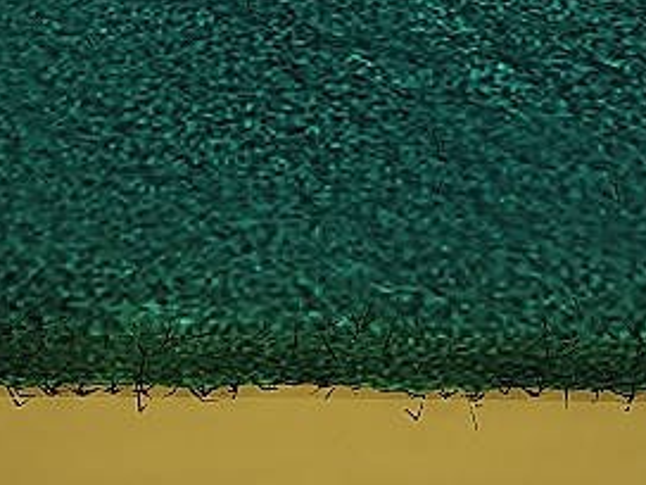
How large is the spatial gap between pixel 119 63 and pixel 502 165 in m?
0.021

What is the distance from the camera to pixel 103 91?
79 millimetres

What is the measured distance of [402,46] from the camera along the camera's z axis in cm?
8.2

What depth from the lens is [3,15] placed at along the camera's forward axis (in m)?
0.083

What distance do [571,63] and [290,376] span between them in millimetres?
23

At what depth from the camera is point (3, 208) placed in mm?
74

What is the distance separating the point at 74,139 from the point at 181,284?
0.011m

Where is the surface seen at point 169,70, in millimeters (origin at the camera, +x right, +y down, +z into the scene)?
(-8, -9, 80)

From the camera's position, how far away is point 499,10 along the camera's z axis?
0.276 feet

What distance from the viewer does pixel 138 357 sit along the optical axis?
7.1 centimetres

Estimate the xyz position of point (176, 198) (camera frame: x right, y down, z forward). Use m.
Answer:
(-0.007, -0.002, 0.075)

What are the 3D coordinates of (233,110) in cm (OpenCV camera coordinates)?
(-0.5, -0.7, 7.9)

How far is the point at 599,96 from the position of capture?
0.262 ft

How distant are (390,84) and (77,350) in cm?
2.2

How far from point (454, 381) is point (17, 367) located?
0.067 feet

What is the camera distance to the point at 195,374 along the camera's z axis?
0.237ft

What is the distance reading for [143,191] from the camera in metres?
0.075

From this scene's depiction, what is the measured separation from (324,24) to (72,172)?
1.7 cm
